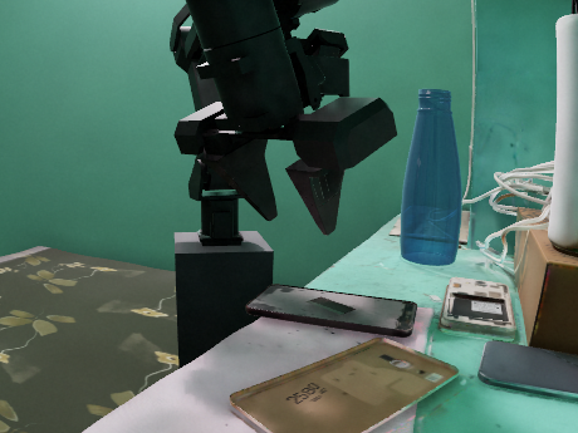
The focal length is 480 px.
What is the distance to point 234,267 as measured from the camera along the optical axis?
0.679 metres

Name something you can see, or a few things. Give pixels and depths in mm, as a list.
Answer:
- tan phone back cover (321, 426): 263 mm
- blue plastic water bottle (437, 232): 613 mm

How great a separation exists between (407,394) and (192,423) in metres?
0.141

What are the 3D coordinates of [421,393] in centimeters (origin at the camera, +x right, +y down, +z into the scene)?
(9.1, 11.7, 30.1)

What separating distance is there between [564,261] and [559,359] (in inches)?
3.13

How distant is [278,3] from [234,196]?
0.410 metres

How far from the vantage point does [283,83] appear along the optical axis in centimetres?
32.0

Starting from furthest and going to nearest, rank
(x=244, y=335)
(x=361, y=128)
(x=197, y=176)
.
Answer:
(x=197, y=176) → (x=244, y=335) → (x=361, y=128)

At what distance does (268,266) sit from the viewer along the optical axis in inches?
27.19

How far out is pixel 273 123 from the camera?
0.326m

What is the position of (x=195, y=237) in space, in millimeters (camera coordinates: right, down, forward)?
(-148, 33, 755)

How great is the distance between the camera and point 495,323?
406 millimetres

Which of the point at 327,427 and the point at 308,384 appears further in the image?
the point at 308,384

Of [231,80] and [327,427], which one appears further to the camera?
[231,80]

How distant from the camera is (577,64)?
0.347m

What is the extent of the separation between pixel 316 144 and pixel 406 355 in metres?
0.182

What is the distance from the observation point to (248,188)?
39.4 cm

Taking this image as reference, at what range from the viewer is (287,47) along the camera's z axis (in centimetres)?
32.4
